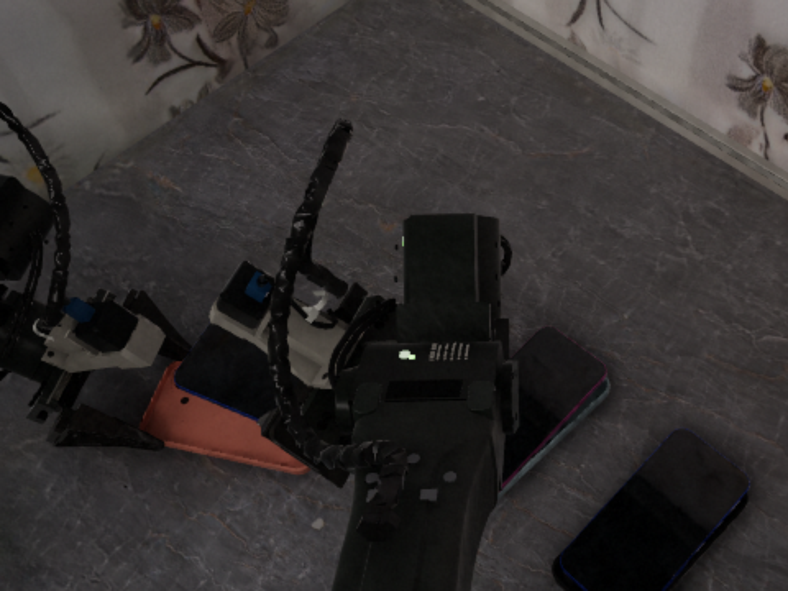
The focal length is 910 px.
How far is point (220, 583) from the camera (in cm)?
68.6
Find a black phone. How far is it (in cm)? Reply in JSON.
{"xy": [650, 532], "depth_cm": 66.7}
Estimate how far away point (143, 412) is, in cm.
77.0
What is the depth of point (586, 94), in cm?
94.3
